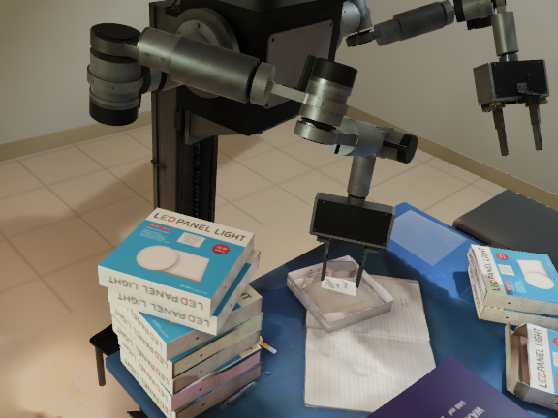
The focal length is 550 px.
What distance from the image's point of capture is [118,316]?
909mm

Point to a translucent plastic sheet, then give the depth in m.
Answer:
(435, 239), 1.373 m

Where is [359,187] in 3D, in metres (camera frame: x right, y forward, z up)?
(0.156, 1.069, 0.042)

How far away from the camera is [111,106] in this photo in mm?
840

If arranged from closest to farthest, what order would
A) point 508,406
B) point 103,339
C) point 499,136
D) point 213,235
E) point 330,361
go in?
point 508,406 < point 213,235 < point 330,361 < point 499,136 < point 103,339

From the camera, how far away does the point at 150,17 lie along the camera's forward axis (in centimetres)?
122.5

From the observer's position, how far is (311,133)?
2.541ft

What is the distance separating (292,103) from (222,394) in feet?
1.88

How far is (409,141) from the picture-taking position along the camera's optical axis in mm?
989

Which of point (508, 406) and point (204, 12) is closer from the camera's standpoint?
point (508, 406)

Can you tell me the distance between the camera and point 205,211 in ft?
4.94

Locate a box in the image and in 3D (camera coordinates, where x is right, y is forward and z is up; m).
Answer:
[245, 330], at (-0.054, 0.902, -0.197)

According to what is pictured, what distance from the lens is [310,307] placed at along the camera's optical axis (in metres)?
1.12

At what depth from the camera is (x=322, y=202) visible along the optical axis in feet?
3.59

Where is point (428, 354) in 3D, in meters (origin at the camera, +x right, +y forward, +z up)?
(0.289, 1.068, -0.282)

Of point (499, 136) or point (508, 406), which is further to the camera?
point (499, 136)

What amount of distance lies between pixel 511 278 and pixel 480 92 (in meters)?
0.40

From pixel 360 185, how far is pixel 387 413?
45.2cm

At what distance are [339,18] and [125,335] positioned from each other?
749 millimetres
